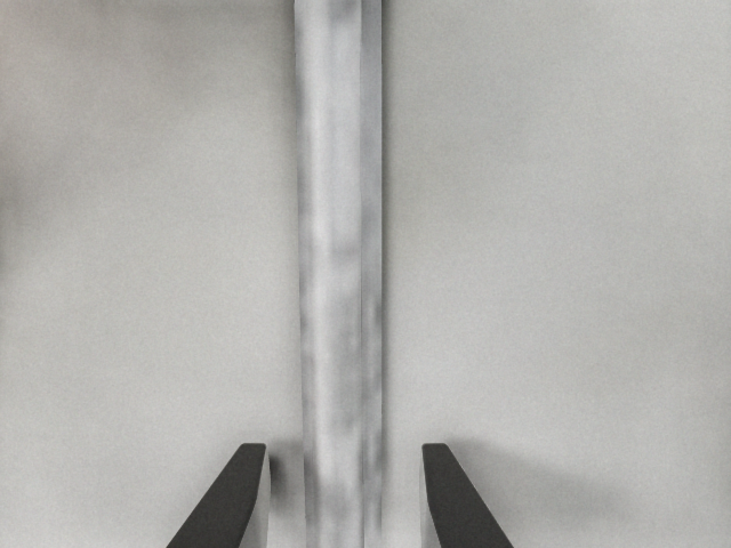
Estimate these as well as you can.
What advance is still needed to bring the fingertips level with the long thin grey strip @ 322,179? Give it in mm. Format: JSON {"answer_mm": 10}
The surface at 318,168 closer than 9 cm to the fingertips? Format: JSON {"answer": true}
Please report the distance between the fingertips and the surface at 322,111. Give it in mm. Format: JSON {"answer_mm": 57}
